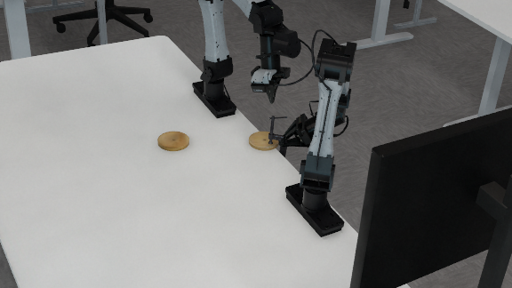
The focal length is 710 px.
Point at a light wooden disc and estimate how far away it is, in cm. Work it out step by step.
Pixel: (175, 138)
Edges: (157, 141), (189, 141)
Apparent size = 189 - 157 = 32 px
Physical size ≈ 9.1 cm
Distance = focal length × physical size / apparent size = 710 × 9.1 / 32 = 201.9 cm
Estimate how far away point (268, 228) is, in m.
1.808
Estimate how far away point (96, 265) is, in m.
1.636
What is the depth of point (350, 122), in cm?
366.4
